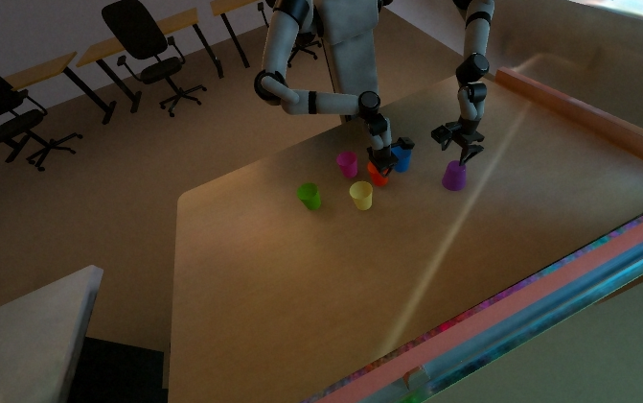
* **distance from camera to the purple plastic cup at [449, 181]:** 33.2 inches
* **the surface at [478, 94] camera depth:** 25.6 inches
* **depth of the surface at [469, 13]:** 27.2 inches
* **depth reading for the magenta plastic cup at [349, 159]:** 40.2 inches
